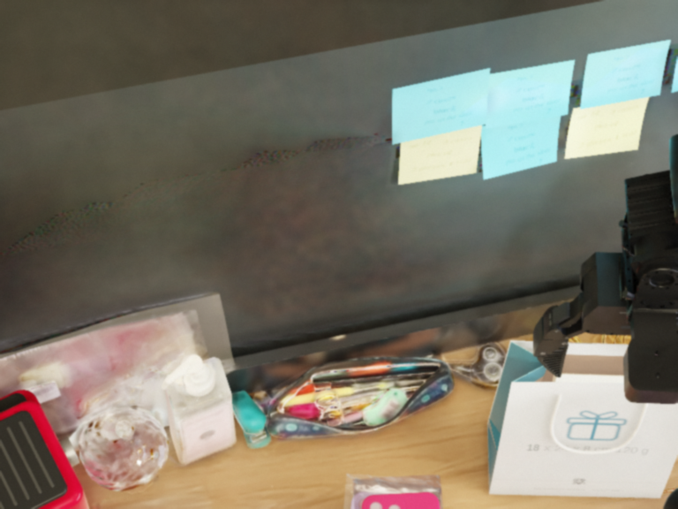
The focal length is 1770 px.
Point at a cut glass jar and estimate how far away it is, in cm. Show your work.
Pixel: (137, 457)
Edges: (79, 450), (168, 450)
Size in the image = 168 - 79 = 89 px
Actual size ≈ 9.2 cm
Distance = focal length × actual size / size in the image = 1770 × 9.2 / 89 = 183.0 cm
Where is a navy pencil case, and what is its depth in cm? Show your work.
Pixel: (444, 377)
Edges: (349, 358), (360, 432)
Size in the image = √((360 - 349)² + (432 - 358)²) = 75 px
Actual size ≈ 8.2 cm
Distance = focal length × actual size / size in the image = 1770 × 8.2 / 75 = 193.5 cm
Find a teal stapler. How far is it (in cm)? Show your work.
Pixel: (242, 411)
Edges: (240, 391), (263, 447)
Size in the image = √((263 - 240)² + (447 - 391)²) = 61 px
Actual size ≈ 6.5 cm
Distance = focal length × actual size / size in the image = 1770 × 6.5 / 61 = 188.6 cm
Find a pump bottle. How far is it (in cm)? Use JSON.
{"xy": [196, 425], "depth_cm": 180.4}
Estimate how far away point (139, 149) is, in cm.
154.0
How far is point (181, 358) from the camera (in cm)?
182.1
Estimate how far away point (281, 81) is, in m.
1.498
